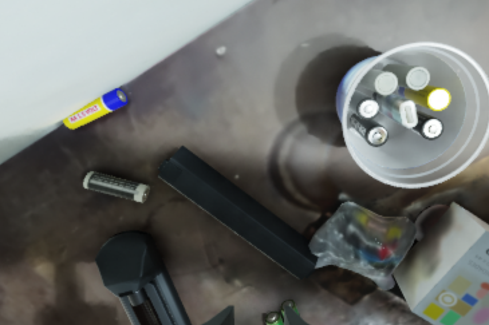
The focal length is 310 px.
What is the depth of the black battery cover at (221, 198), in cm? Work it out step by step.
Actual size ≈ 14.9 cm
Edges: (170, 160), (314, 268)
Apparent size = √((314 - 170)² + (268 - 160)²) = 180 px
Distance = focal length · actual size / apparent size = 310 · 14.9 / 180 = 25.7 cm
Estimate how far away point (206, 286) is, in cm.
28.5
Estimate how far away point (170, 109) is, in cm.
24.8
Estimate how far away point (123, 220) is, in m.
0.272
